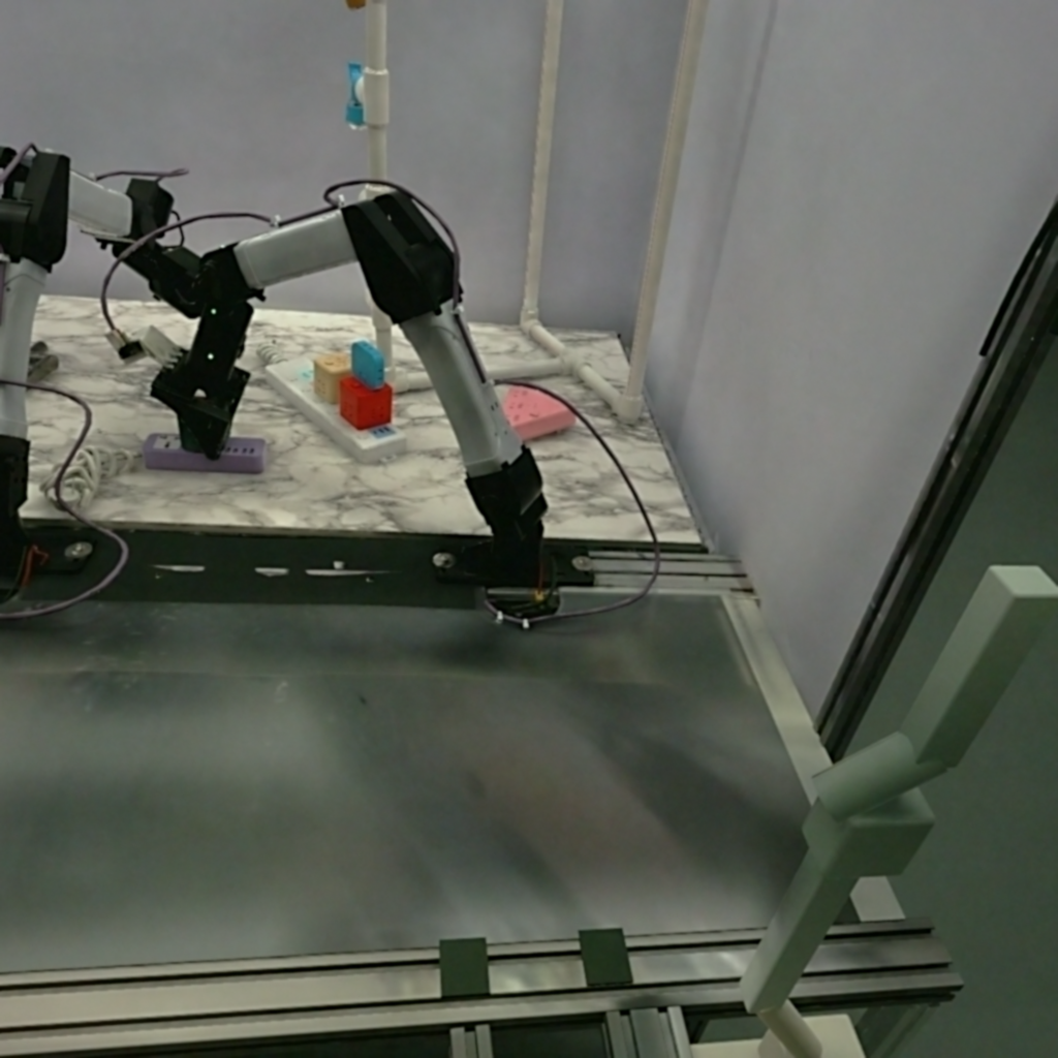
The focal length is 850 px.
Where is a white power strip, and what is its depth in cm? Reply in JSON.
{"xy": [373, 448], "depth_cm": 122.9}
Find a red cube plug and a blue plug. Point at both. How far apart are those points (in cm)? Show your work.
Red cube plug: at (354, 402), depth: about 123.3 cm
Blue plug: at (372, 358), depth: about 120.4 cm
Difference across the image: about 6.6 cm
Depth difference = 123.3 - 120.4 = 2.9 cm
Straight-line distance = sqrt(difference across the image^2 + depth difference^2) = sqrt(6.6^2 + 2.9^2) = 7.2 cm
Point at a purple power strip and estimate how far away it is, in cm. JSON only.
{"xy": [239, 457], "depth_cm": 116.8}
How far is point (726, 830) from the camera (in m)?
0.80
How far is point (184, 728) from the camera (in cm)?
82.2
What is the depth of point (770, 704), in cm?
93.7
